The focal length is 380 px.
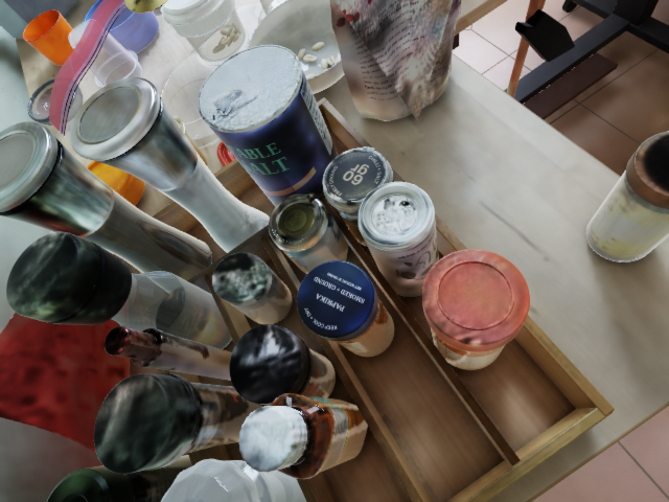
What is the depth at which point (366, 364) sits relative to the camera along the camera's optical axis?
1.060 feet

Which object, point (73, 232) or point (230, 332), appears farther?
point (230, 332)

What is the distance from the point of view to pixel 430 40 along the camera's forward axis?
1.108 feet

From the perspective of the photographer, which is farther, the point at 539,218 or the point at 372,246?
the point at 539,218

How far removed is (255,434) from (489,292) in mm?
140

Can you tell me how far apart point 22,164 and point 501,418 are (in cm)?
36.2

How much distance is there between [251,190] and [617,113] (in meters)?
1.46

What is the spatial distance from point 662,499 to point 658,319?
3.218 feet

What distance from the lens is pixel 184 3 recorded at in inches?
18.91

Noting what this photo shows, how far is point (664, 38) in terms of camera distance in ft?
4.22

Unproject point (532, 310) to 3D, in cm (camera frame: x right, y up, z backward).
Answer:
(16.3, -4.8, -31.4)

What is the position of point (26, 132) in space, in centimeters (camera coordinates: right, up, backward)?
(-19.5, 7.5, -24.3)

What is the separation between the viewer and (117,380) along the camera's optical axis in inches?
13.54

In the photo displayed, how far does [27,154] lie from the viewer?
0.24 m

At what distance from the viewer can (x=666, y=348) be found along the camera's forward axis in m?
0.28

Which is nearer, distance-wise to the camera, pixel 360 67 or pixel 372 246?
pixel 372 246

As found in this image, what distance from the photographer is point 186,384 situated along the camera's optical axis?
23.9 centimetres
